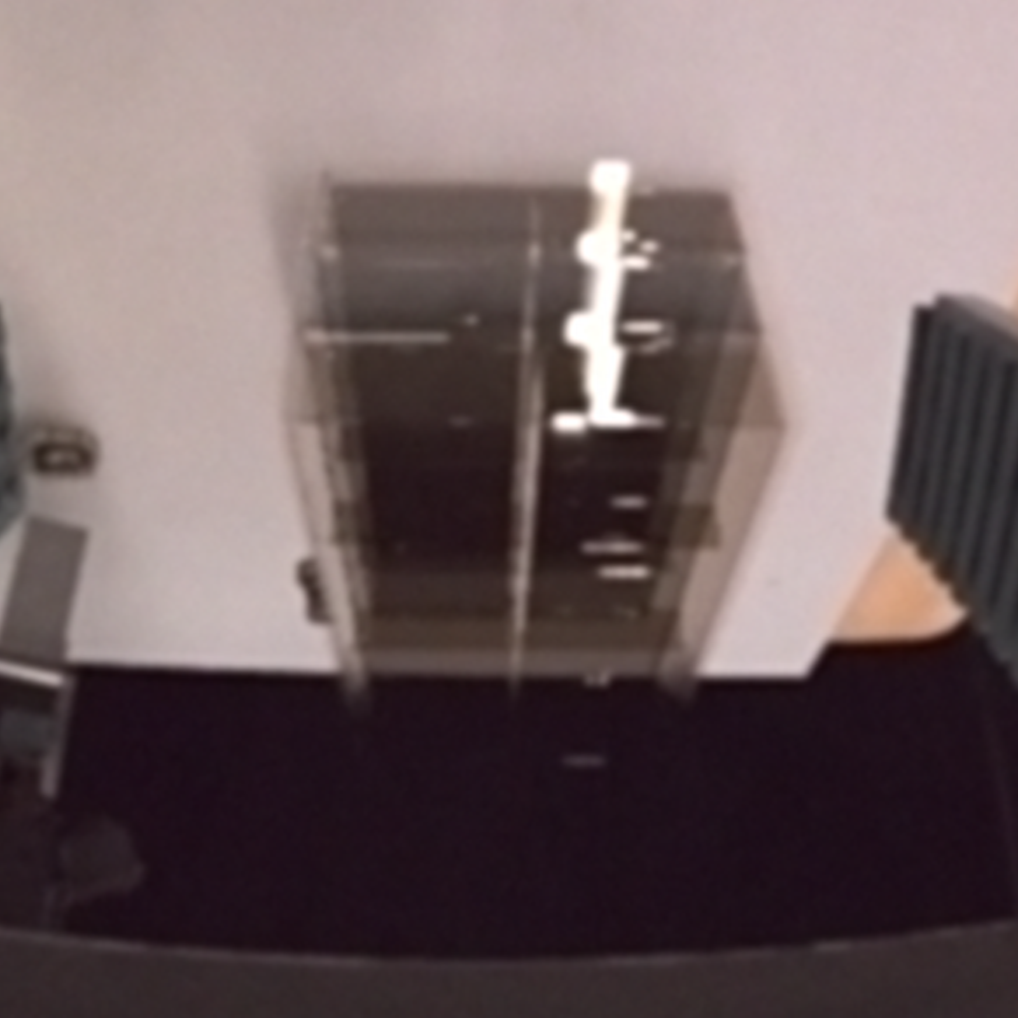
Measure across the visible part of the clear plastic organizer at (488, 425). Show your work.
True span ≈ 13.1 cm
Edges: (283, 460), (790, 460)
Span in the image = 790 − 283 = 507 px
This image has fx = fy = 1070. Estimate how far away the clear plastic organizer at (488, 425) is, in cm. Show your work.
Depth = focal length × true span / span in the image = 1070 × 13.1 / 507 = 27.6 cm
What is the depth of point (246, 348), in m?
0.383
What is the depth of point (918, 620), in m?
0.600
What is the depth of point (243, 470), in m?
0.444
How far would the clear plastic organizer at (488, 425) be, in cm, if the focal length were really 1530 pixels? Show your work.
Depth = focal length × true span / span in the image = 1530 × 13.1 / 507 = 39.5 cm
